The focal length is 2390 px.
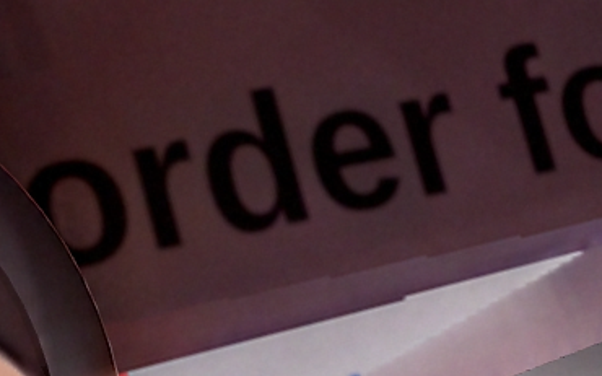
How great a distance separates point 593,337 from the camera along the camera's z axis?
352mm

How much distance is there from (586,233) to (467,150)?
0.073ft

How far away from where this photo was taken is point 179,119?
33.3 centimetres

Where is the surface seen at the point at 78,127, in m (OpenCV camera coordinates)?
(-0.030, -0.008, 0.327)

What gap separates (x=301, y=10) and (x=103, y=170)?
41mm

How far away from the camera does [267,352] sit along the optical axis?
0.33 metres

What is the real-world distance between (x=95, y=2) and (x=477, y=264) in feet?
0.22

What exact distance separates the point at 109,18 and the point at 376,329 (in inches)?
2.27

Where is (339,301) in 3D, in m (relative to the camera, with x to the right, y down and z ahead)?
(0.005, 0.016, 0.336)

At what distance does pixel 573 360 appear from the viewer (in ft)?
1.15

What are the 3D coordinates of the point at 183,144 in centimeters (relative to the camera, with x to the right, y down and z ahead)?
(-1.6, -0.6, 33.3)

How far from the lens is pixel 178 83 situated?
33.5 centimetres

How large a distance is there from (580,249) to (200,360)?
64 mm

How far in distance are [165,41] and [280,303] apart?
40mm

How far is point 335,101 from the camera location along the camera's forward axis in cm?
34.4

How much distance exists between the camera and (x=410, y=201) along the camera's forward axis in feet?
1.13

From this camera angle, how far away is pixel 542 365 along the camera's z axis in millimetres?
349

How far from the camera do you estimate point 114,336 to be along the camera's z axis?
1.053ft
